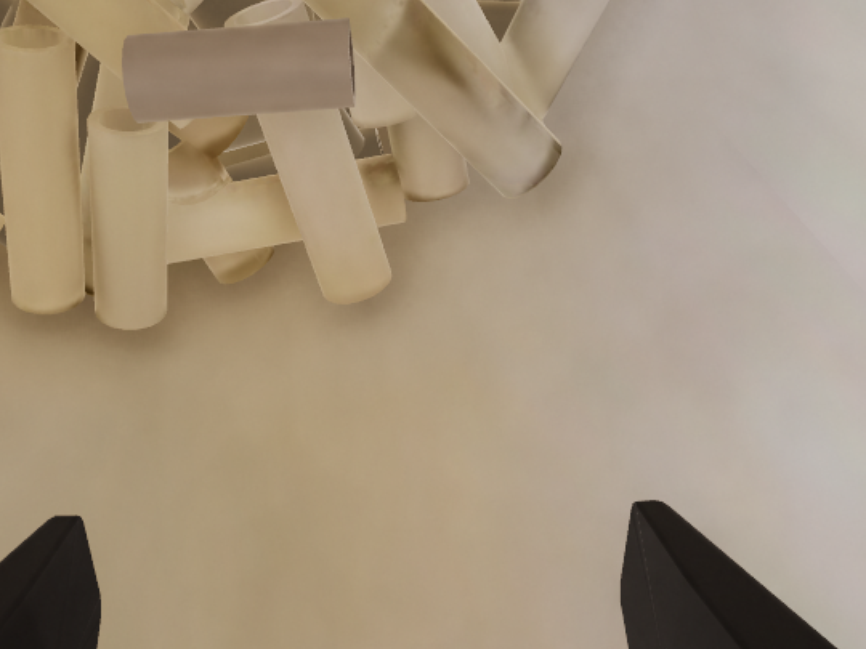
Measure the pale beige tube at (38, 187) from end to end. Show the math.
Real size: about 6.5 cm
Edges: (31, 25), (44, 313)
Apparent size = sqrt((44 - 31)^2 + (313 - 25)^2) = 288 px
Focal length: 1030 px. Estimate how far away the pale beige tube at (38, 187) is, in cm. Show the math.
Distance = focal length * real size / apparent size = 1030 * 6.5 / 288 = 23.2 cm
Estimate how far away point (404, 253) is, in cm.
25.5
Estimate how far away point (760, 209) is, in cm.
17.7
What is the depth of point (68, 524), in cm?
10.1
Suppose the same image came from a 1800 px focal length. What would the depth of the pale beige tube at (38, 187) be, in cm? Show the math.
Distance = focal length * real size / apparent size = 1800 * 6.5 / 288 = 40.6 cm
